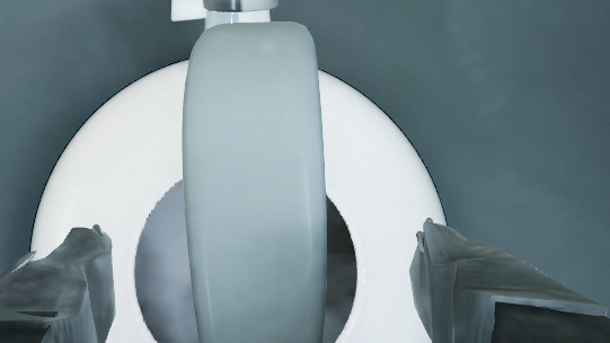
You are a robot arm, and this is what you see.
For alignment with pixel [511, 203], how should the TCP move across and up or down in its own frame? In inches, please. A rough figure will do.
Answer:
right 3, down 3
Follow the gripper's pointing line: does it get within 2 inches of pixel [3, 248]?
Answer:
No
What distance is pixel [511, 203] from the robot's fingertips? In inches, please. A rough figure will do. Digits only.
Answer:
6
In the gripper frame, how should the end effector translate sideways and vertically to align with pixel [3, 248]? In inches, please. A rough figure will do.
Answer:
left 3, down 4
